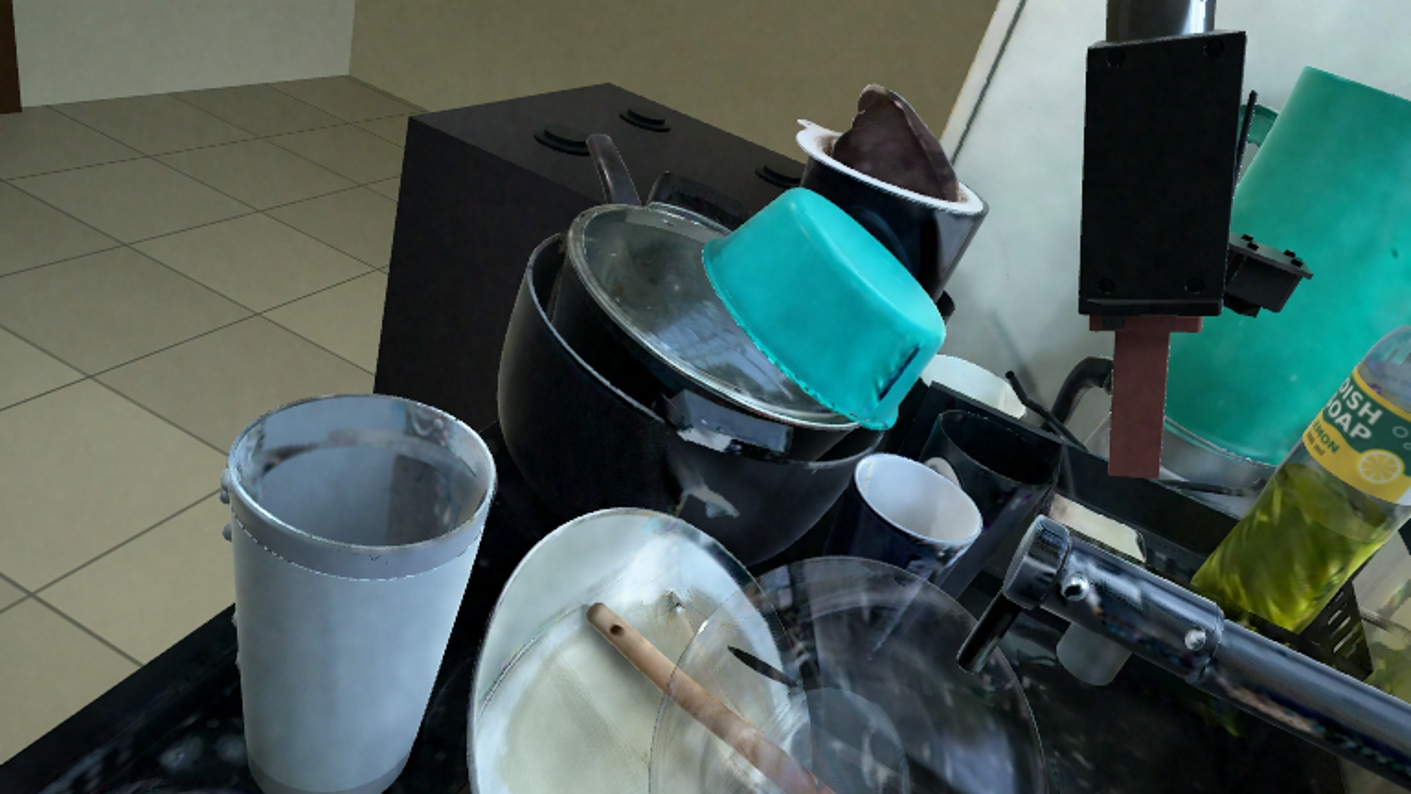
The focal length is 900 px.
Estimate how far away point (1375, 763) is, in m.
0.228
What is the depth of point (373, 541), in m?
0.398
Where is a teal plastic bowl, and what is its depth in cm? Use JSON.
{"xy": [812, 263], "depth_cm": 52.1}
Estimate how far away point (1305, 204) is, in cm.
55.1
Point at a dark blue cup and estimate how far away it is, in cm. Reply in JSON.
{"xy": [921, 521], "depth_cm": 56.9}
